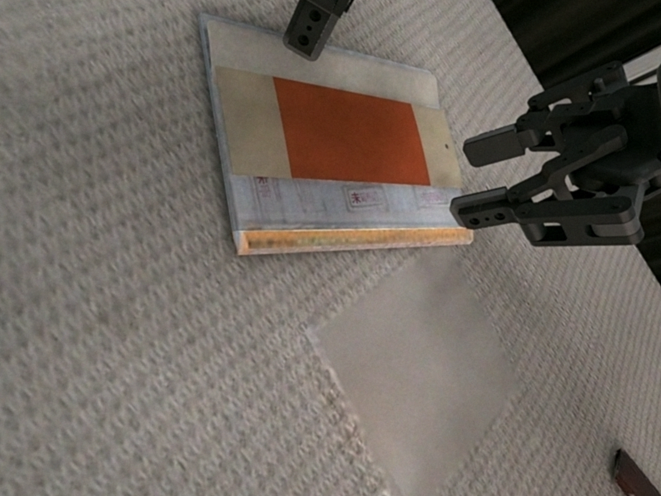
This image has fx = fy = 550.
The spot at pixel 300,54 and the beige orange card seen at 334,137: how much farther off is the second one?
0.056 metres
What is the true 3D distance from the beige orange card seen at 334,137 to the spot at pixel 350,160?
0.019 metres
Report the depth value at the notebook seen at 299,226.
0.324 metres
